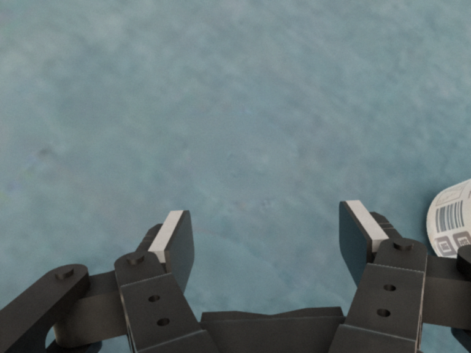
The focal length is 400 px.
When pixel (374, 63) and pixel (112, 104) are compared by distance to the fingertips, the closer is pixel (112, 104).
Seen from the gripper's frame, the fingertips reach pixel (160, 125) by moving 7 cm left, 2 cm up and 13 cm forward.
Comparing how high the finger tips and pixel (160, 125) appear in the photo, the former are lower.
